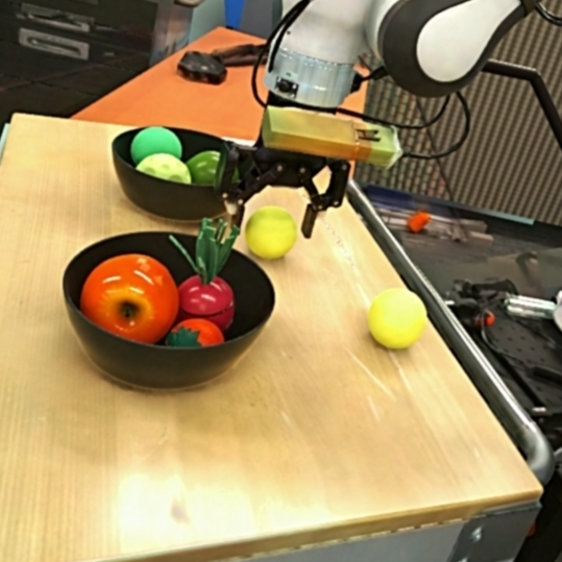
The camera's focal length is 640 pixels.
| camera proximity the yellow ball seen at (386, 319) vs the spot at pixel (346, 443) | spot at pixel (346, 443) |
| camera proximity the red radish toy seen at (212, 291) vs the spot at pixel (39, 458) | spot at pixel (39, 458) |
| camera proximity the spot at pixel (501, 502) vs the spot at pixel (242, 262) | spot at pixel (501, 502) |
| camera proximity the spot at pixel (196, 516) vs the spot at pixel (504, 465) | spot at pixel (196, 516) |
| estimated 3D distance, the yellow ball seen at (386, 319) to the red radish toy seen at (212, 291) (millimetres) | 170 |
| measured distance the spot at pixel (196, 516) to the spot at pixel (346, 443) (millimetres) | 133 |
